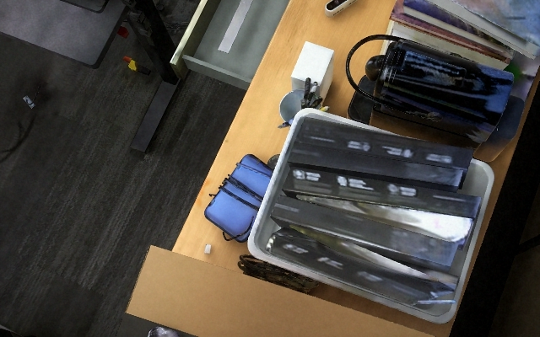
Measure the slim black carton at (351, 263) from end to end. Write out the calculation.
True span ≈ 28.4 cm
Edges: (270, 238), (447, 294)
Span in pixels = √((447 - 270)² + (294 - 238)²) = 186 px
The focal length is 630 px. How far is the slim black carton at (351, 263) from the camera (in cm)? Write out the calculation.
Depth = focal length × true span / span in pixels = 630 × 28.4 / 186 = 96.2 cm
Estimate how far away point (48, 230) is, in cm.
219.0
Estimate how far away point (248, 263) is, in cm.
106.3
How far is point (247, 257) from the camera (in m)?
1.119
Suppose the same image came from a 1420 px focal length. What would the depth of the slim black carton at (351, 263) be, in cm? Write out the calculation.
Depth = focal length × true span / span in pixels = 1420 × 28.4 / 186 = 216.8 cm
